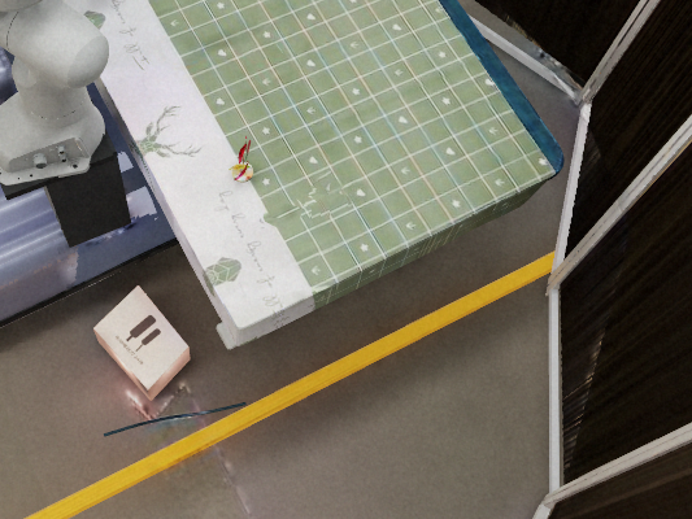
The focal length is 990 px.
> I want to know how far the point at (35,280) is from the camera. Use m. Just the number.
2.15
> I want to know how far the small carton near (149,356) is from the camera. Use m. Just the number.
2.31
> I want to know how far the point at (614,166) is from the camera. Use m. Just the number.
2.30
> I want to know how far the point at (425,64) is from the camera. Use m. Just the number.
1.96
> I want to know how far the point at (225,187) is from the camera. Use m. Just the number.
1.82
> I want to know how far the point at (318,94) is from the camera. Use m. Just the number.
1.91
